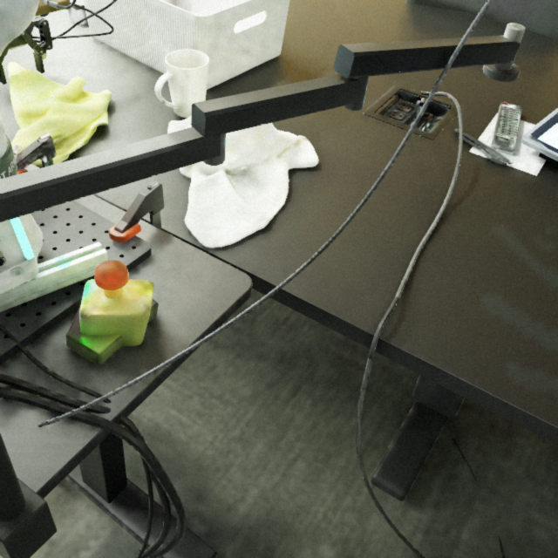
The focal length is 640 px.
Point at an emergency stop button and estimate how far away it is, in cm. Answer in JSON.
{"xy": [112, 321], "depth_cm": 73.0}
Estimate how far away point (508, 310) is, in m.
0.936
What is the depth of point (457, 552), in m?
1.421
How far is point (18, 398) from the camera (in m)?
0.700
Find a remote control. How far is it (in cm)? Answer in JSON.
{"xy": [508, 118], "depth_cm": 131.1}
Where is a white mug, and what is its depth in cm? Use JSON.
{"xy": [182, 89], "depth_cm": 119.9}
